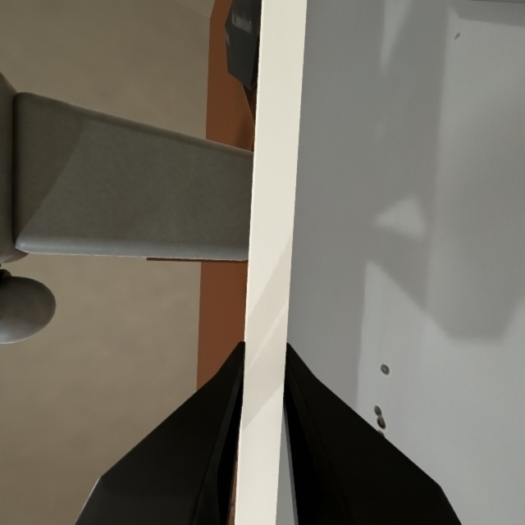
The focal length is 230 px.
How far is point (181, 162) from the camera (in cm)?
30.1
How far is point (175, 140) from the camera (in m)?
0.296
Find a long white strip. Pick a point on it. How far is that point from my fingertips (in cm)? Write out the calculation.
Where the fingertips would meet: at (263, 351), depth: about 11.6 cm
Long white strip: at (271, 261), depth: about 9.4 cm
Forward = object depth - fingertip depth = 9.4 - 11.6 = -2.2 cm
Right of the fingertips: about 0.3 cm
Down from the fingertips: about -4.5 cm
Straight-line distance = sqrt(forward^2 + right^2 + down^2) = sqrt((-2.2)^2 + 0.3^2 + (-4.5)^2) = 5.0 cm
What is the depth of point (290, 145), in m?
0.093
